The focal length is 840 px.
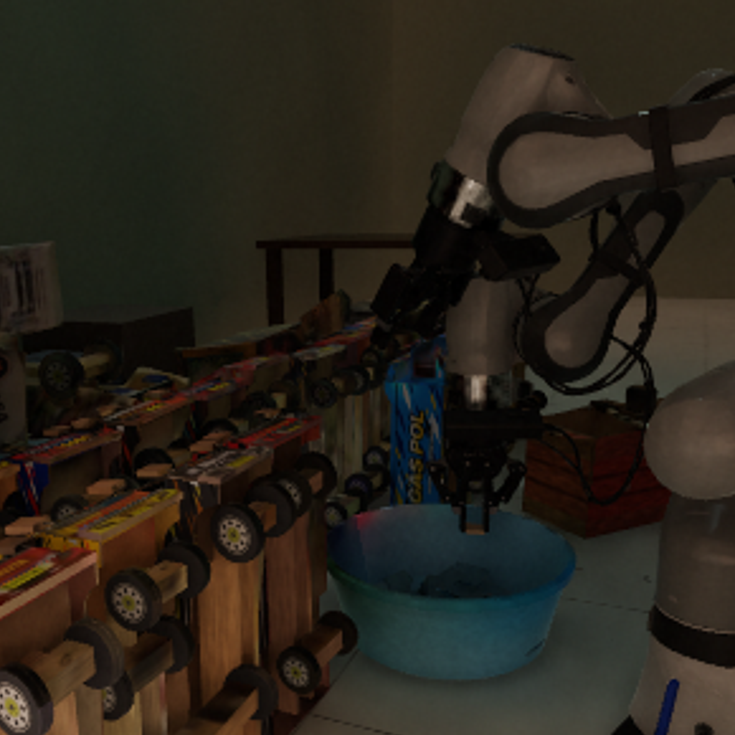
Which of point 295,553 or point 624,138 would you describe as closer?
point 624,138

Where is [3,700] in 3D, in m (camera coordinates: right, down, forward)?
(-0.210, 0.193, 0.462)

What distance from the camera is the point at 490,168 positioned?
783mm

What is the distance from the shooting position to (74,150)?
2.558 metres

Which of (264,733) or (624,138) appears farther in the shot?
(264,733)

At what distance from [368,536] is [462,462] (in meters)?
0.182

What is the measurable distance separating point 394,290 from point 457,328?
20.8cm

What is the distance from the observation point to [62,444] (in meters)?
0.784

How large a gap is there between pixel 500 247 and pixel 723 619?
0.421 m

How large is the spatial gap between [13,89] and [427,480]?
1.671m

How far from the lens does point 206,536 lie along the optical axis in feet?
2.381

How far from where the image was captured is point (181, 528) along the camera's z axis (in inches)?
28.12

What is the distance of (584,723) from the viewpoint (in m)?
0.926

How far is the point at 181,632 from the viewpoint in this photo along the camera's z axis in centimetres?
62.9

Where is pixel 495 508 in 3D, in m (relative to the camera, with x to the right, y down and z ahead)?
(0.174, 0.195, 1.168)

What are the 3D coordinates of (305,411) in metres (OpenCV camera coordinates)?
(-0.099, 0.071, 1.313)

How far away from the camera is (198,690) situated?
2.527 feet

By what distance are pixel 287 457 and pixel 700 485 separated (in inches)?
15.55

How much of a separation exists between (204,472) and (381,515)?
56.8 centimetres

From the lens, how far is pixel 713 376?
0.794m
